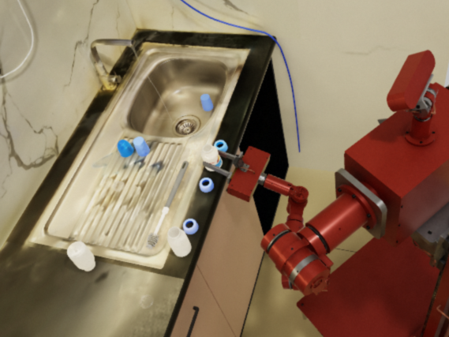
(1) Test: the frosted bottle at [76, 250] width greater than 0.31 ft?
A) No B) Yes
Solution: A
(2) Between the bottle brush at [153, 241] and the frosted bottle at [76, 250], how far is it?
A) 0.2 ft B) 0.4 ft C) 0.1 ft D) 0.7 ft
Solution: D
(3) Find the depth of the metal tap at [114, 42].
A) 3.1 ft B) 5.8 ft C) 10.8 ft D) 1.7 ft
Solution: B
(4) Give me the range from the camera to the frosted bottle at [76, 250].
A) 1.3 ft B) 4.7 ft C) 3.0 ft D) 2.0 ft
Solution: B
